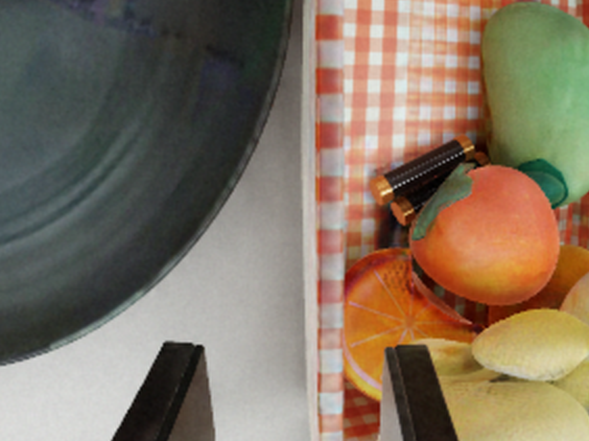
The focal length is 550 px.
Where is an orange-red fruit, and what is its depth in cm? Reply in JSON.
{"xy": [489, 214], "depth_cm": 17.1}
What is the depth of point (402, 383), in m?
0.073
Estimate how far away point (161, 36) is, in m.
0.184
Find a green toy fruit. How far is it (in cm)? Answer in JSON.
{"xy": [550, 128], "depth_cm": 18.5}
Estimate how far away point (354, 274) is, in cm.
18.8
